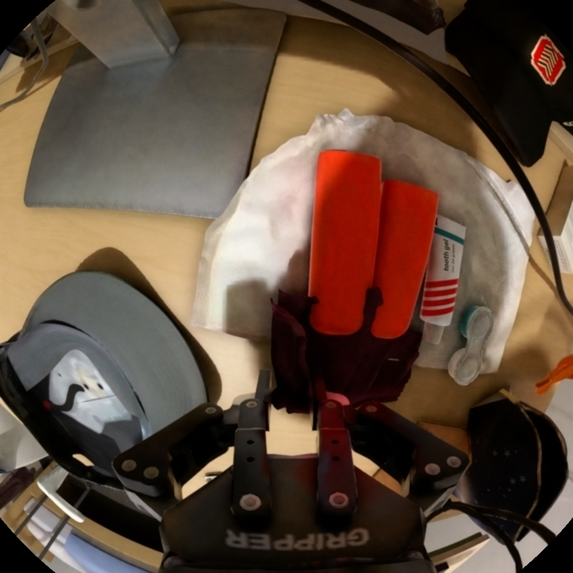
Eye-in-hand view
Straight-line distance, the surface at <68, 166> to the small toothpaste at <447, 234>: 31.5 centimeters.
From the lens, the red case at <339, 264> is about 14.4 centimeters away.
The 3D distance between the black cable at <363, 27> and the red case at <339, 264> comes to 13.3 centimeters.
